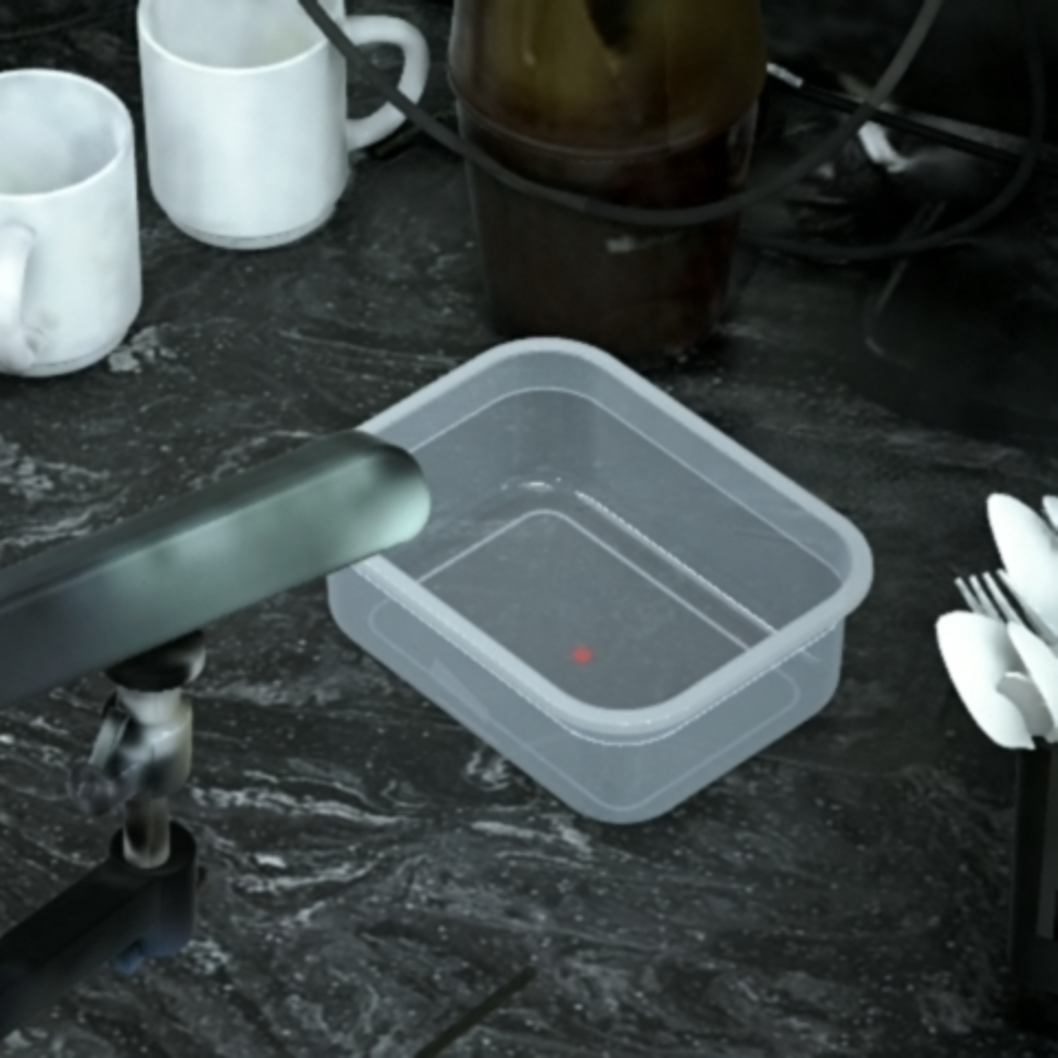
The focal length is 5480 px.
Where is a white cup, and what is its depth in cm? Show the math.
Position in the image: (49, 168)
Edges: (23, 70), (39, 376)
Size in pixels = sqrt((39 - 23)^2 + (376 - 70)^2) = 306 px
True size ≈ 11.4 cm
Depth = focal length * true size / size in pixels = 5480 * 11.4 / 306 = 204.2 cm
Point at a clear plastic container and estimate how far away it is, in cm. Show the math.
Position in the image: (624, 618)
Edges: (362, 423), (798, 724)
Size in pixels = sqrt((798 - 362)^2 + (724 - 423)^2) = 530 px
True size ≈ 18.8 cm
Depth = focal length * true size / size in pixels = 5480 * 18.8 / 530 = 194.4 cm
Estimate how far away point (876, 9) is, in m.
2.133
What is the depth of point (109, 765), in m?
1.542
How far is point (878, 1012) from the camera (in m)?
1.797
